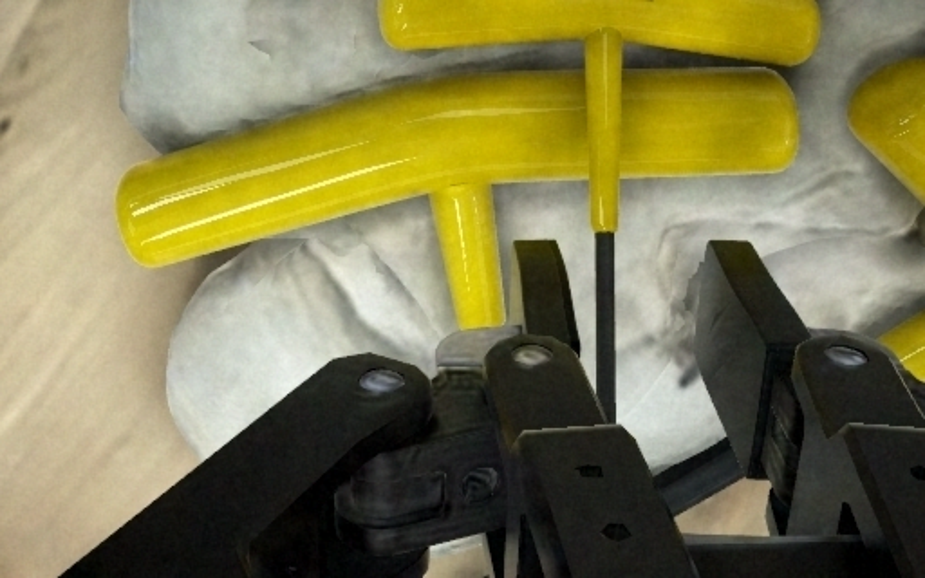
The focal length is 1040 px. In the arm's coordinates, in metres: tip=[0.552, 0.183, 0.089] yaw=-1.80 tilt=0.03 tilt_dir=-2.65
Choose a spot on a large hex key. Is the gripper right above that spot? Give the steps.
Large hex key: pixel (206, 194)
Where the gripper would land: (613, 262)
Offset right in the image ≈ -0.072 m
Offset up in the image ≈ 0.007 m
Image right, in the arm's axes = (cos(yaw), sin(yaw)) = (cos(-1.80), sin(-1.80)) = (-0.227, -0.974)
Image up, in the arm's axes = (-sin(yaw), cos(yaw)) = (0.974, -0.227)
Move = offset right · image right + offset up · image up = -0.072 · (-0.227, -0.974) + 0.007 · (0.974, -0.227) = (0.023, 0.069) m
Target = tip + move = (0.552, 0.183) + (0.023, 0.069) = (0.575, 0.252) m
Distance to move = √(0.023² + 0.069²) = 0.073 m
Lined up (within 0.02 m)? 0.073 ≥ 0.02, so no
